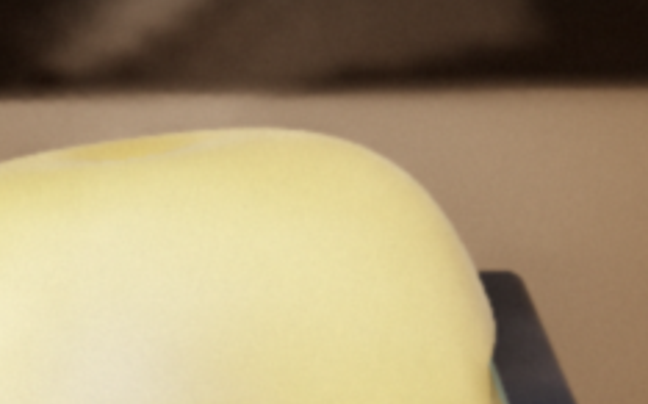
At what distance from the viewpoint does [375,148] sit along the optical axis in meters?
0.196

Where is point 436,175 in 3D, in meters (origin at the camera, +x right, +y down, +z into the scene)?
(0.015, -0.003, 0.197)

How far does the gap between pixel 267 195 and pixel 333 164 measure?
0.010m

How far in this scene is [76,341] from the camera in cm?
11.0

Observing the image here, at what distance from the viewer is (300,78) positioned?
19.6 centimetres

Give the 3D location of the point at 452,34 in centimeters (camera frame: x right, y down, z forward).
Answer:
(1.7, -2.2, 19.6)

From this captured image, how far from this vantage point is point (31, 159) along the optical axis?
13.9cm

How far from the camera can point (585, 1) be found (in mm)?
197

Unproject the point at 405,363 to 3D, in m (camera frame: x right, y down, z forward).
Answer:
(0.006, 0.013, 0.119)

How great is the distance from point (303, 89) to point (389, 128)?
0.012 metres

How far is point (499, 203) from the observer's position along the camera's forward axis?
0.646 feet

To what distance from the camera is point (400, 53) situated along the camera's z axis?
0.196 metres

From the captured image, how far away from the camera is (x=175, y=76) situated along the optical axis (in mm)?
195

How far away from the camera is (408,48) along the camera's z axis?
19.6 cm
